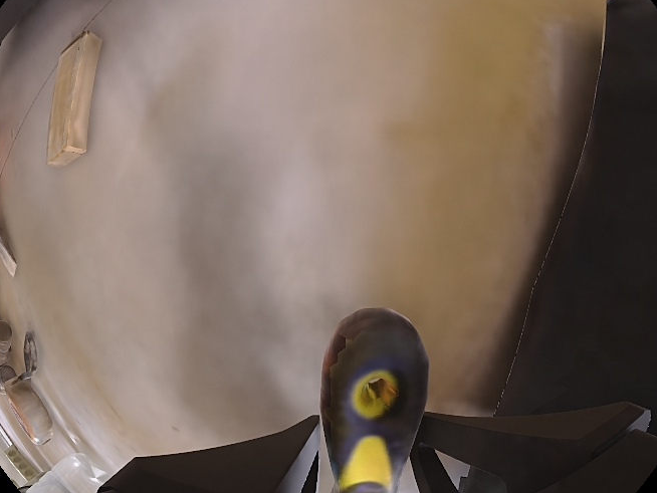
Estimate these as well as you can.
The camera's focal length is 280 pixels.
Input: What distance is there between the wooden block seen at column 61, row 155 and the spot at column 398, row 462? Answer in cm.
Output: About 23.0 centimetres
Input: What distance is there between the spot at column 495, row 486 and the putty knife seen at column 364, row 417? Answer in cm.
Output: About 8.1 centimetres
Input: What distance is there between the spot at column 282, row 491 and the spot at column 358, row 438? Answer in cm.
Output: About 4.8 centimetres
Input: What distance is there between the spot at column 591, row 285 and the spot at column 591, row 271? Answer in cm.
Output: About 0.6 centimetres
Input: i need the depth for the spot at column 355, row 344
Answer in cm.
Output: About 6.3 centimetres
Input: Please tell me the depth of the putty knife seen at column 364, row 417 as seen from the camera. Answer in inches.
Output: About 2.5 inches
